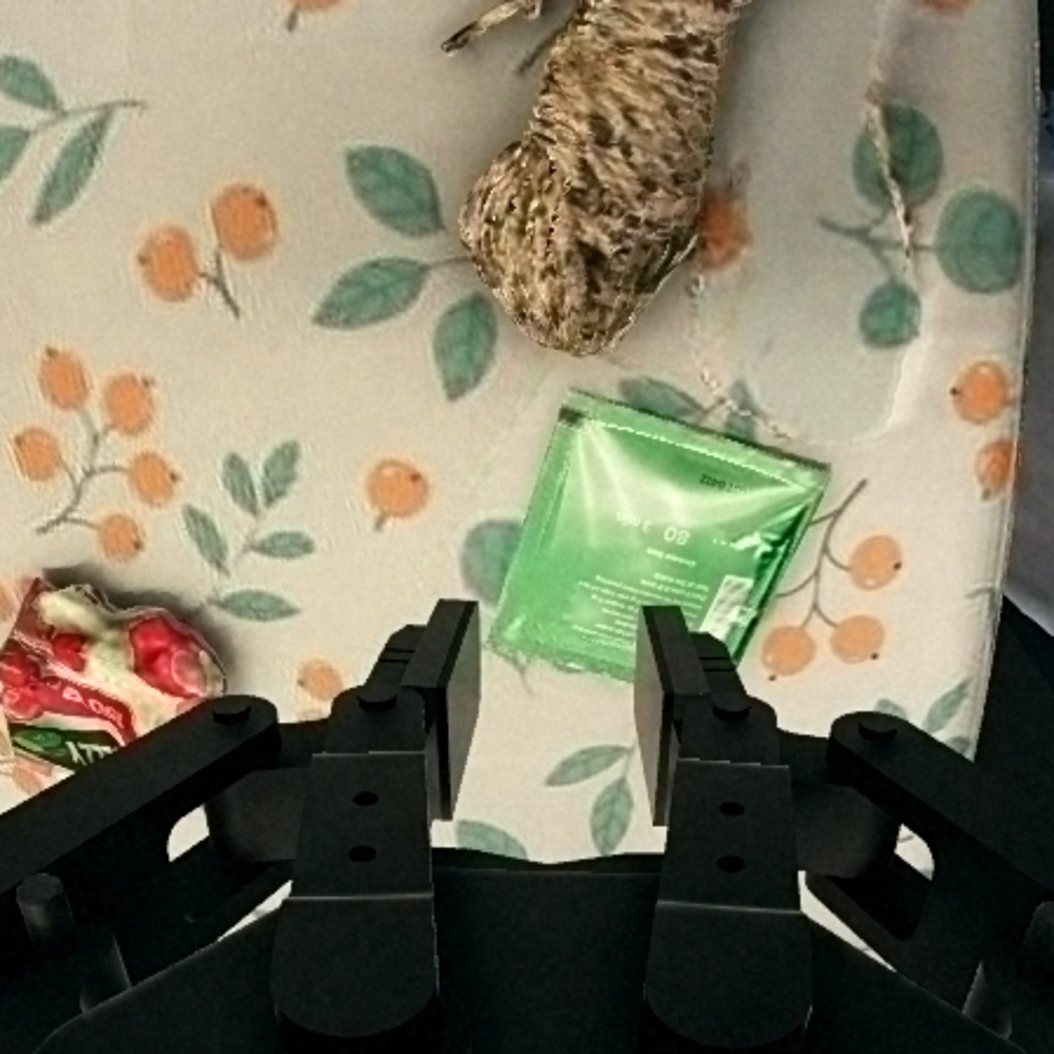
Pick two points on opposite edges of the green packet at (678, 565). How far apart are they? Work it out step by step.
Actual size ≈ 8.9 cm
Endpoints: (526, 517), (772, 596)
Apparent size = √((772 - 526)² + (596 - 517)²) = 258 px
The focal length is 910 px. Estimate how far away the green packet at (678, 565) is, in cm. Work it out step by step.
Depth = focal length × actual size / apparent size = 910 × 8.9 / 258 = 31.4 cm
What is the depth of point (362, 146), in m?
0.245
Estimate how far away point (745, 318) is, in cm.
27.0
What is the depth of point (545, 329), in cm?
24.7
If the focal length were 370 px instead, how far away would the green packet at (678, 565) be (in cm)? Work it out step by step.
Depth = focal length × actual size / apparent size = 370 × 8.9 / 258 = 12.8 cm
